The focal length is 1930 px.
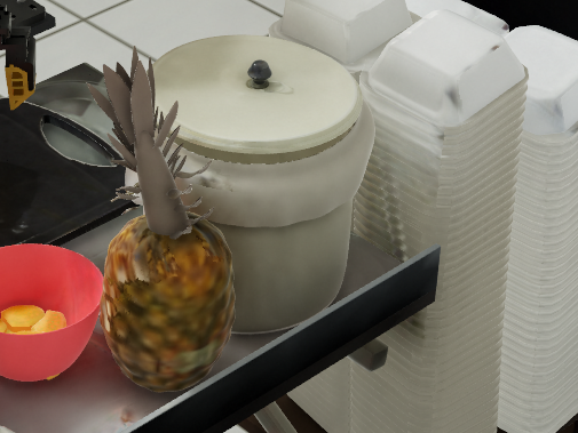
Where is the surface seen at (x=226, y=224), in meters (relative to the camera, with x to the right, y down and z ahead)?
(-0.056, 0.007, 1.722)

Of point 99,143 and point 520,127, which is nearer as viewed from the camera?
point 520,127

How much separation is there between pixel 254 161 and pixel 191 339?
30.6 cm

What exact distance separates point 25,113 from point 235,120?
43.4 centimetres

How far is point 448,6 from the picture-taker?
81.97 inches

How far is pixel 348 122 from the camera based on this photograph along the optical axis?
1718 mm

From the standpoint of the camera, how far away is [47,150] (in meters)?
2.005

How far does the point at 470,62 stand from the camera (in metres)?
1.809

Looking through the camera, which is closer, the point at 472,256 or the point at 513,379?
the point at 472,256

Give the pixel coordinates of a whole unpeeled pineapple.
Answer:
(150, 261)

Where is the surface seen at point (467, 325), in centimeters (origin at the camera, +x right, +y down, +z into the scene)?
(18.3, 11.1, 198.0)

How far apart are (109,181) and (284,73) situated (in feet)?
0.942

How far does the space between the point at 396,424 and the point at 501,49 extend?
451 millimetres

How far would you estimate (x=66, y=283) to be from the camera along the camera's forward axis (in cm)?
178.8

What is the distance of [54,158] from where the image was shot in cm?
199.4

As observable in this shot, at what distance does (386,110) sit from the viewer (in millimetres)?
1848

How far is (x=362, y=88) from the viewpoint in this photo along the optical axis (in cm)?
187.0
